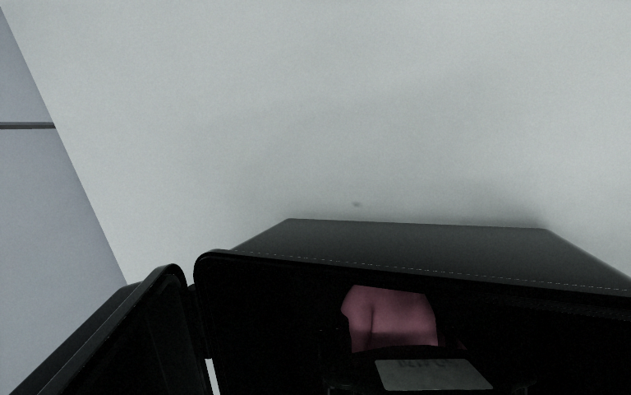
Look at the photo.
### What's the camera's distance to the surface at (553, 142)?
about 6.1 inches

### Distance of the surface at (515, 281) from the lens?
about 3.7 inches

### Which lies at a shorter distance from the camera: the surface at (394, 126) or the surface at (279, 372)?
the surface at (394, 126)

